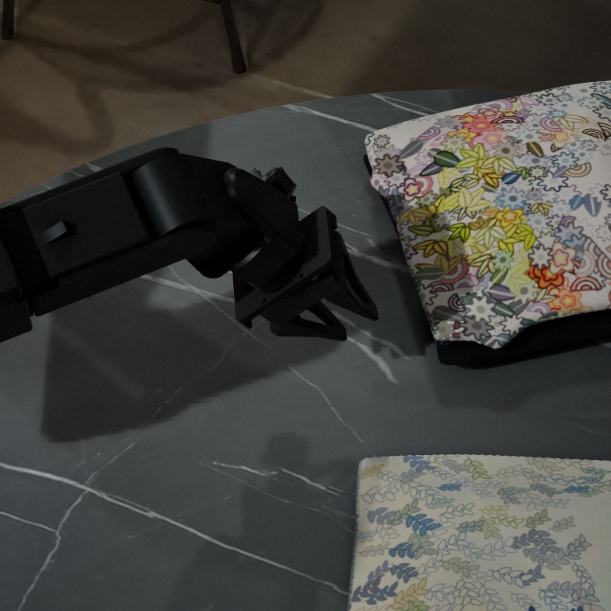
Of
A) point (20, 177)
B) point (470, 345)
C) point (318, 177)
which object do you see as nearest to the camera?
point (470, 345)

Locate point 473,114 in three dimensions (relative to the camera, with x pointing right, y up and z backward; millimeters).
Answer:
(157, 179, -2113)

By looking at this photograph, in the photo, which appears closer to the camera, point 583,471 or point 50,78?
point 583,471

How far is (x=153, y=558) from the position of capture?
6.037 ft

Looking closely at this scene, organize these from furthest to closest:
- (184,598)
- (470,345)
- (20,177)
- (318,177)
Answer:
(20,177) > (318,177) > (470,345) > (184,598)

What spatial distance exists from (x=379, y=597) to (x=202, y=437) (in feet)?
0.79

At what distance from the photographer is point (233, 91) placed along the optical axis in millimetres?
3463

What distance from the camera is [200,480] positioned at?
189.7 cm

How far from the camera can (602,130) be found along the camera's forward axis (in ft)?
6.79

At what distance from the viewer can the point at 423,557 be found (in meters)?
1.79

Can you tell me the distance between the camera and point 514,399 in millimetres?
1946

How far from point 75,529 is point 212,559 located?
11.9 cm

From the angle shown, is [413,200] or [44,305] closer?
[44,305]

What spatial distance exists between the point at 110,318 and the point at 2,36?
1.63m

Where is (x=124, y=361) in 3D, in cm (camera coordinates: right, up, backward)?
(-16.0, -5.0, -199.9)

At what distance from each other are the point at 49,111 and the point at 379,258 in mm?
1467

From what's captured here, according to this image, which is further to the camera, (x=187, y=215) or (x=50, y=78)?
(x=50, y=78)

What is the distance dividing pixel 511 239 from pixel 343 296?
224mm

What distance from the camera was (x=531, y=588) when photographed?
5.743 feet

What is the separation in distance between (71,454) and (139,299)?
0.628 feet

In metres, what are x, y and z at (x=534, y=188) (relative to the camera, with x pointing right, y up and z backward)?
(0.204, 0.104, -2.015)

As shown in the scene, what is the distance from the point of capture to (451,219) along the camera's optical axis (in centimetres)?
201.7

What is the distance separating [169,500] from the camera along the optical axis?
1884 millimetres
